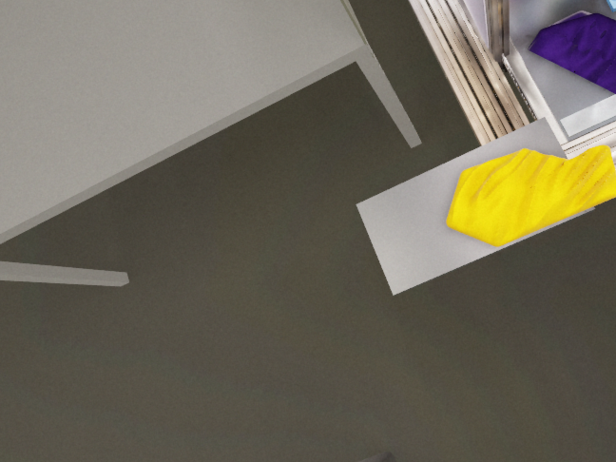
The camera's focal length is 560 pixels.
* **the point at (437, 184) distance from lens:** 104.1 centimetres
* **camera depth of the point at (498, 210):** 94.4 centimetres
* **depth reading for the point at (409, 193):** 105.9 centimetres
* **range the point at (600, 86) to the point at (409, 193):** 39.7 centimetres
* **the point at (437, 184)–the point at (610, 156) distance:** 30.5 centimetres
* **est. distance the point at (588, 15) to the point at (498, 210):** 41.3 centimetres
